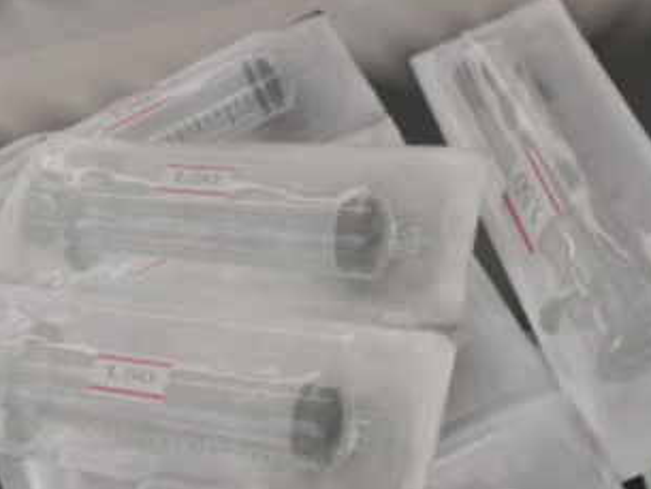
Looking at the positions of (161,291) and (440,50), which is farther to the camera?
(440,50)

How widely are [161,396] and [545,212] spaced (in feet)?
0.35

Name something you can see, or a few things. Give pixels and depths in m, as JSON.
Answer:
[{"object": "white syringe pack", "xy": [581, 216], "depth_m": 0.298}]

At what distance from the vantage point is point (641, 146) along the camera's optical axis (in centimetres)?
33.4

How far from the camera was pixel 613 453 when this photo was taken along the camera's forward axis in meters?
0.29

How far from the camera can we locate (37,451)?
300mm

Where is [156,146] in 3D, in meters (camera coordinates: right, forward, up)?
(-0.050, 0.343, 0.029)

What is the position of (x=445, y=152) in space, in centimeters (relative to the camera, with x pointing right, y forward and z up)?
(3.1, 31.6, 2.4)

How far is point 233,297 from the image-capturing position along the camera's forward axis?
0.31 m

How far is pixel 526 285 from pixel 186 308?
0.09 metres

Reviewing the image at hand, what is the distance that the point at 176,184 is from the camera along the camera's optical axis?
0.30 metres

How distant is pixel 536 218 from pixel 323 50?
0.11 metres

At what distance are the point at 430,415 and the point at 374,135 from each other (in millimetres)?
106

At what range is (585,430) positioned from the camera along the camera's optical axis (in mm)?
293

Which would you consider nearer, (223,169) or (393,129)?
(223,169)

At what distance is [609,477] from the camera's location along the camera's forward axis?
285 mm

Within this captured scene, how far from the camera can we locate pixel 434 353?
29.1 cm

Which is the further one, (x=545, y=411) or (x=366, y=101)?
(x=366, y=101)
